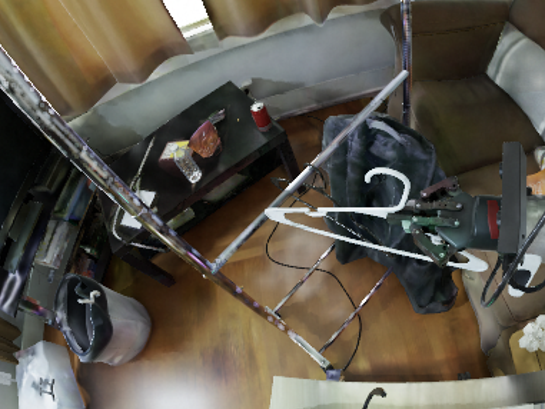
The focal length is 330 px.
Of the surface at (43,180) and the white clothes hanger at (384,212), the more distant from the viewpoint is the surface at (43,180).
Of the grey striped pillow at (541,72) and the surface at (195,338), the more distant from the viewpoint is the surface at (195,338).
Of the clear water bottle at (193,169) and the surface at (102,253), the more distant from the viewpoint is the surface at (102,253).
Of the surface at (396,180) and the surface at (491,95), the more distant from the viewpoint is the surface at (491,95).
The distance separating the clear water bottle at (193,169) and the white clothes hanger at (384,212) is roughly 98cm.
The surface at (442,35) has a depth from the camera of 118cm.
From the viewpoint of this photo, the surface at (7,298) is 122cm away.
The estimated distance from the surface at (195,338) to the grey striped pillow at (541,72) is 191cm.
